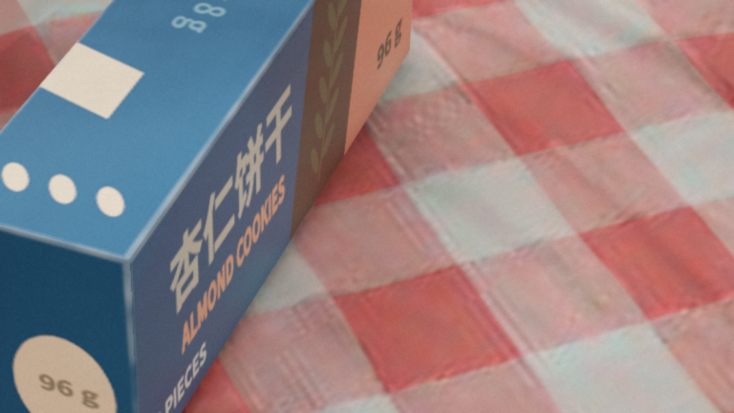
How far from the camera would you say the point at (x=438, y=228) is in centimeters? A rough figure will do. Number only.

46

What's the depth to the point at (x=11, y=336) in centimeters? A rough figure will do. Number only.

38

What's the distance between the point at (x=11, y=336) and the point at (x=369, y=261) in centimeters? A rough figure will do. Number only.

10

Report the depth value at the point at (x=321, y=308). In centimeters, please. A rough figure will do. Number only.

43

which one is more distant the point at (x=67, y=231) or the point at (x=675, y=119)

point at (x=675, y=119)

